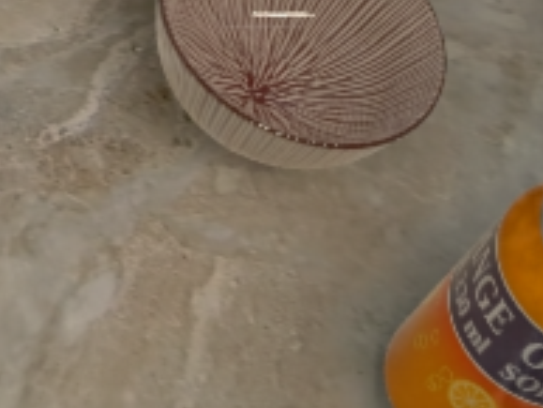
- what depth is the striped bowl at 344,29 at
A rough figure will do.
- Maybe 68 cm.
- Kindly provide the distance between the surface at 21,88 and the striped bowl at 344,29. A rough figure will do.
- Approximately 13 cm.
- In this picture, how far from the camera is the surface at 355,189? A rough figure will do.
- I'd estimate 68 cm.
